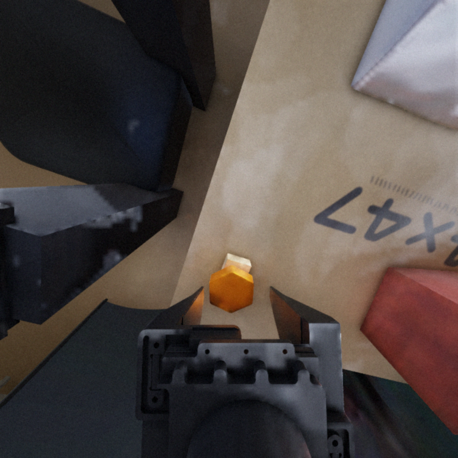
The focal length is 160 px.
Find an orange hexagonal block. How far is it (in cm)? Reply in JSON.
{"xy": [233, 290], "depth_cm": 16.6}
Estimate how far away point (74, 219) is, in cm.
23.0
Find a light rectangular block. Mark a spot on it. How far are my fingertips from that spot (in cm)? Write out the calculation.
Where the fingertips would meet: at (237, 293), depth: about 17.6 cm
Light rectangular block: at (243, 265), depth: about 17.3 cm
Ahead = object depth - fingertip depth = 17.3 - 17.6 = -0.3 cm
Right of the fingertips: about 0.7 cm
Down from the fingertips: about -3.1 cm
Distance = sqrt(ahead^2 + right^2 + down^2) = sqrt((-0.3)^2 + 0.7^2 + (-3.1)^2) = 3.2 cm
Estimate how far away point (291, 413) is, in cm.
7.3
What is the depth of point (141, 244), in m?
0.468
